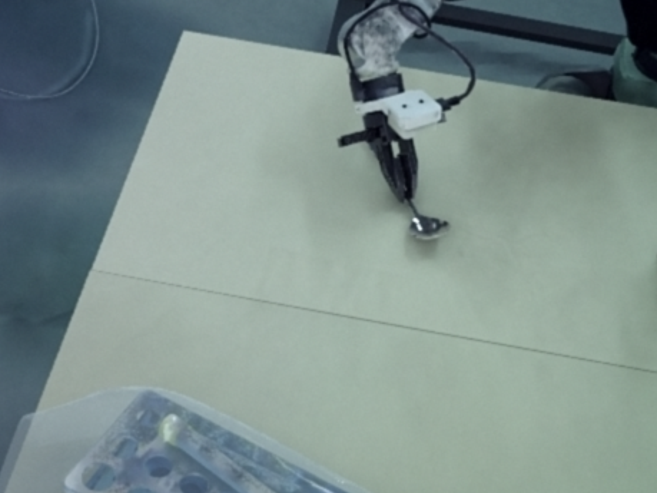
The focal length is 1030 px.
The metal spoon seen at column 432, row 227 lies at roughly 45 inches from the camera.
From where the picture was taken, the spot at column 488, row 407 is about 40 inches away.
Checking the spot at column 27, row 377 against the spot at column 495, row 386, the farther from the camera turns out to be the spot at column 27, row 377.
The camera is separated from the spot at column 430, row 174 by 48 inches.
